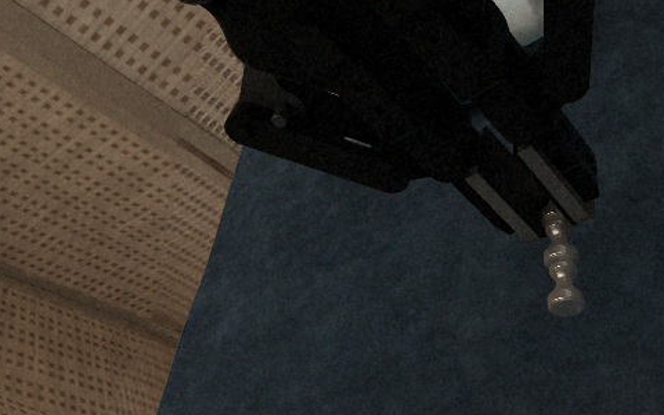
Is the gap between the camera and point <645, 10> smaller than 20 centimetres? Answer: no
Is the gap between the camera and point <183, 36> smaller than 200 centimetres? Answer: yes
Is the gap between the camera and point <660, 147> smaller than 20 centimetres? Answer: no
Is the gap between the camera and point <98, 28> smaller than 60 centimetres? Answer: no
